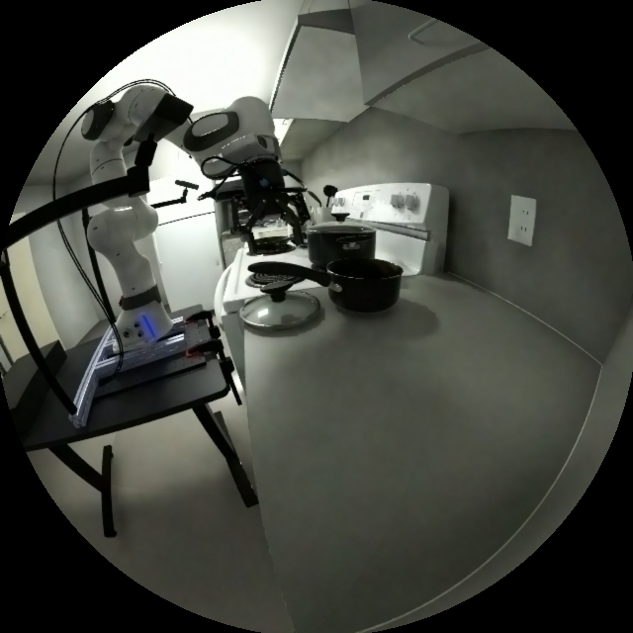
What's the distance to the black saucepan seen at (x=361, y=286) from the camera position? About 14.2 in.
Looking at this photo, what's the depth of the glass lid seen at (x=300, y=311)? About 14.9 in.
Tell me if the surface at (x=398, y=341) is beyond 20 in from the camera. No.
